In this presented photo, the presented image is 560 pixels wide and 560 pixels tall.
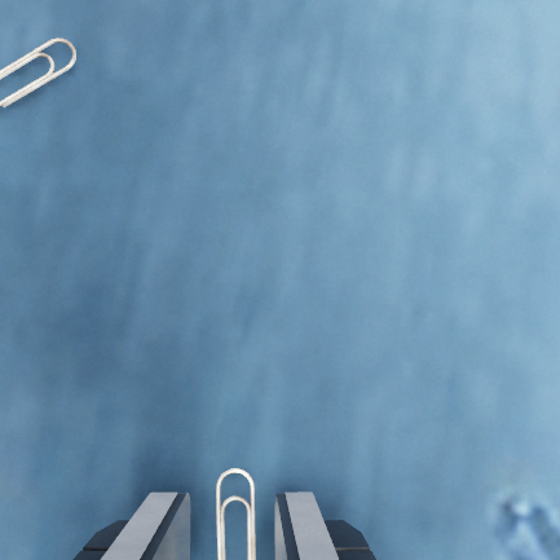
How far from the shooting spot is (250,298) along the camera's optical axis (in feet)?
0.319

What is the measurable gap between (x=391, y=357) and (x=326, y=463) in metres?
0.026

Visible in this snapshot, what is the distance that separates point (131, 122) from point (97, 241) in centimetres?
2.7

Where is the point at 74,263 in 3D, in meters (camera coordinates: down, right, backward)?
(-0.004, -0.044, -0.096)

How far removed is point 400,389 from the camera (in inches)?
3.81

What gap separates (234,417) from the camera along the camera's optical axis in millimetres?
94

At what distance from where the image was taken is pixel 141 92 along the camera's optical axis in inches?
3.98

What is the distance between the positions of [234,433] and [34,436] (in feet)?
0.135

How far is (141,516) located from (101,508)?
27mm

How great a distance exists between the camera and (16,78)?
100mm

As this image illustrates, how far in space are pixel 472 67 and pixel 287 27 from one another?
42 millimetres

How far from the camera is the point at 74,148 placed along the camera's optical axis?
0.325 feet

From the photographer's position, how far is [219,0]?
0.104 metres

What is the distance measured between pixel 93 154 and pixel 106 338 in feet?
0.130

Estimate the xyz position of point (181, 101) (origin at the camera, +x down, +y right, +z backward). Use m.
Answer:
(-0.039, -0.022, -0.101)

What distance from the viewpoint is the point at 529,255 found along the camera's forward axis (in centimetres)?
10.1

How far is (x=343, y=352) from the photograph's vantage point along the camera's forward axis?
0.097 meters

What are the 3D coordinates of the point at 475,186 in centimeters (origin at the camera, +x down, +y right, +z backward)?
(-2.0, 4.2, -10.2)
